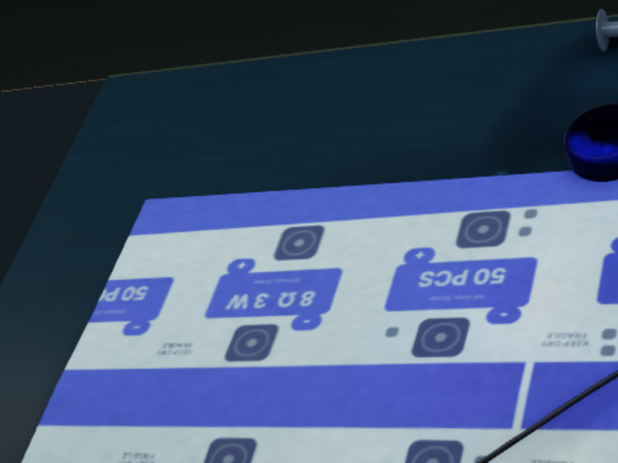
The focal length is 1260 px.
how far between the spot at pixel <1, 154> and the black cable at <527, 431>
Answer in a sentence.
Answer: Going straight from the spot at pixel <1, 154> to the black cable at <527, 431> covers 3.7 feet.
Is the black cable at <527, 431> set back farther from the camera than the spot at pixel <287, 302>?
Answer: nope
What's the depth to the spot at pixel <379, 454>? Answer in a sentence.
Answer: In this image, the depth of the spot at pixel <379, 454> is roughly 4.5 feet.
